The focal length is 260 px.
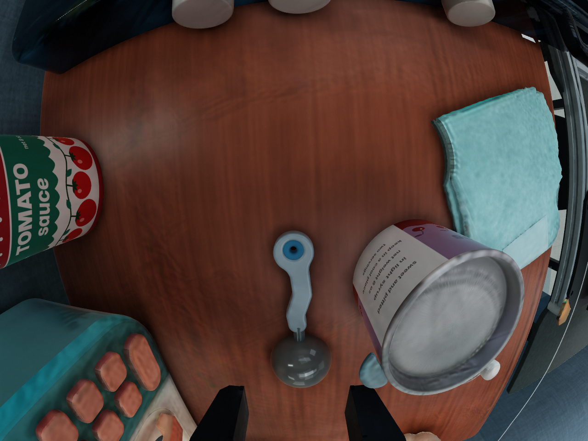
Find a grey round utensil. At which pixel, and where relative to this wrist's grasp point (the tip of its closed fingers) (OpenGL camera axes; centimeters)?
[312,359], offset (0.8, 1.5, -1.5)

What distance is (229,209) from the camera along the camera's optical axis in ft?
0.400

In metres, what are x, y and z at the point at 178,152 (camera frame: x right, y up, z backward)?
(-0.058, 0.034, -0.117)

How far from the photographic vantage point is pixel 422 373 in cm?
8.6

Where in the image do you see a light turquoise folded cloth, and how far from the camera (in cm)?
[484,177], 10.6 cm

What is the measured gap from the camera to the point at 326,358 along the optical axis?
0.413ft

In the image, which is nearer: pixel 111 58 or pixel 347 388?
pixel 111 58

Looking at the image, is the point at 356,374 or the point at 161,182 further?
the point at 356,374

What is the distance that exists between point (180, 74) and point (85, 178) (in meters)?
0.075

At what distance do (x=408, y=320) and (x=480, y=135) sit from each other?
0.324ft

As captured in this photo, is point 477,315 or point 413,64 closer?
point 477,315

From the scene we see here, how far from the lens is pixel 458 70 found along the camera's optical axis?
10.4cm

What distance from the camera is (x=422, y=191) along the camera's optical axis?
0.388 feet

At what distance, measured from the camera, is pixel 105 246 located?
0.419 ft

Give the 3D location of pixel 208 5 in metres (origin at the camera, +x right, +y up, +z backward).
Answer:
(-0.036, 0.091, -0.078)

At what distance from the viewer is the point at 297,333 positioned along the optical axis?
0.127 m

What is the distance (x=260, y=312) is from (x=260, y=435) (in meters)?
0.130

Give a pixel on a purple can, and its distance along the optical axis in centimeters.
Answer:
[386, 269], 9.3 centimeters

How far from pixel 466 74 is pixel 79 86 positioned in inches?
9.27

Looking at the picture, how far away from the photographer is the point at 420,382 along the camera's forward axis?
83 millimetres
